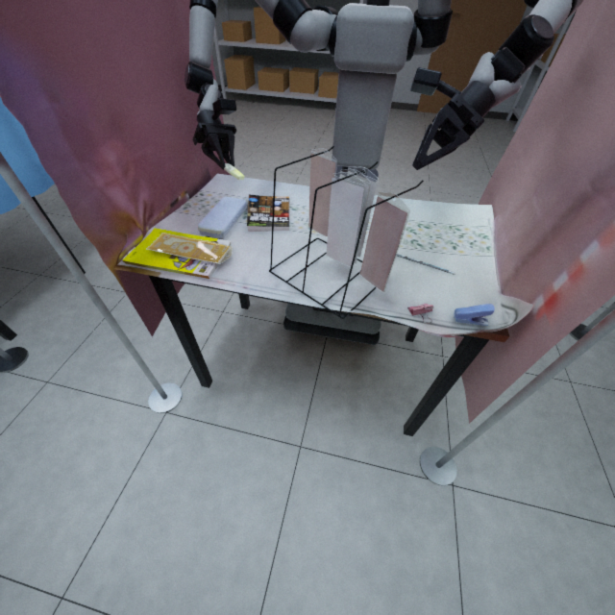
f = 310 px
the surface at (528,378) z-depth ... 1492 mm
the yellow book near (136,258) depth estimate ... 850 mm
depth offset the light blue pencil case near (222,218) relative to the flat rectangular packet near (396,216) ... 357 mm
spatial distance the flat rectangular packet near (396,216) to the blue stapler near (474,317) ... 320 mm
dist the light blue pencil case near (222,218) to the yellow book near (136,258) ... 277 mm
line length the surface at (212,307) to the orange ruler set packet near (182,247) ... 905 mm
